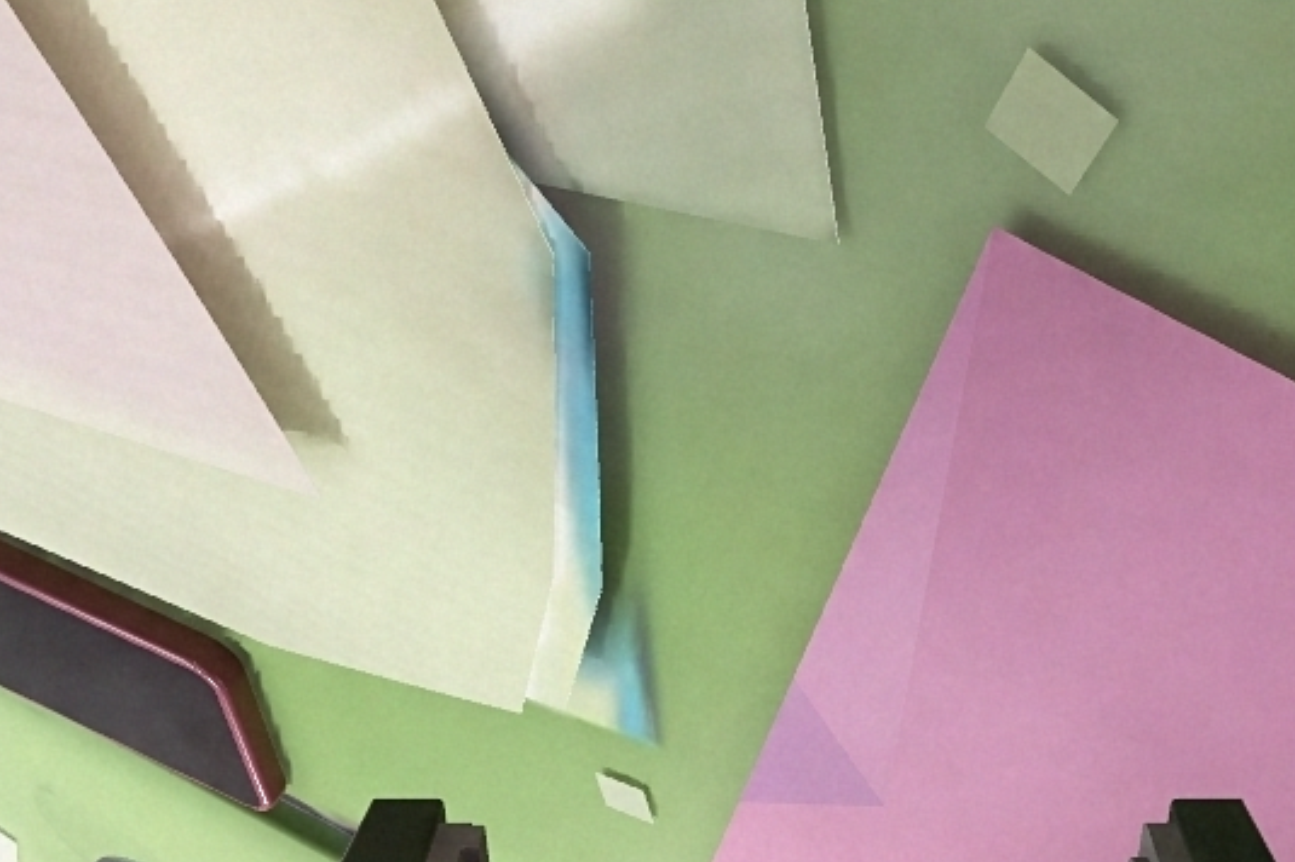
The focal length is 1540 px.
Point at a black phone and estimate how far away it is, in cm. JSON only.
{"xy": [35, 635], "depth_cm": 38.5}
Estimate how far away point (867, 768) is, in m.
0.272
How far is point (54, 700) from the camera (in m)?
0.416
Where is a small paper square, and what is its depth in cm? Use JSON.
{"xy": [1044, 136], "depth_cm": 16.6}
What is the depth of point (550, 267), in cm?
20.6
